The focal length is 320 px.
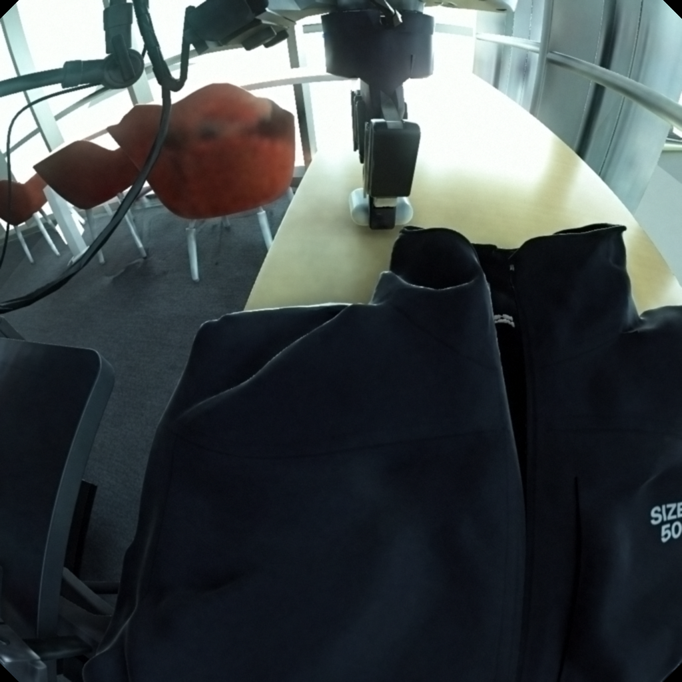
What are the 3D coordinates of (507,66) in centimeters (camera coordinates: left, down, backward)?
(-87.6, -143.9, -110.1)

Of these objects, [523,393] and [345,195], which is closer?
[523,393]

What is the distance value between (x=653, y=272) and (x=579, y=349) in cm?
25.2

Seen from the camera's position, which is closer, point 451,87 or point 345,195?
point 345,195

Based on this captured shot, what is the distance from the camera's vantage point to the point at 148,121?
0.704 m

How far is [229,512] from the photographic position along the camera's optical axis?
5.20 inches

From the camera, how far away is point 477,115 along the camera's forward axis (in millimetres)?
508

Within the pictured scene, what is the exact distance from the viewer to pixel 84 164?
89.9 centimetres

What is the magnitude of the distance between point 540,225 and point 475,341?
0.740 ft

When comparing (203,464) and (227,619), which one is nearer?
(227,619)

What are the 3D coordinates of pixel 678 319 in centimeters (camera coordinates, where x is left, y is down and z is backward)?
(-21.3, -1.4, -12.4)

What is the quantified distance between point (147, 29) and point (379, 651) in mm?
360

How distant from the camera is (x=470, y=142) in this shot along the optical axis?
40.5 cm

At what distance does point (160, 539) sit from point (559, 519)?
0.646ft

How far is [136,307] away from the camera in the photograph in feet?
4.083

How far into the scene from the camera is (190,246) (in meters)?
1.194

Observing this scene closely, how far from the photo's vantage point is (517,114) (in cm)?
54.6
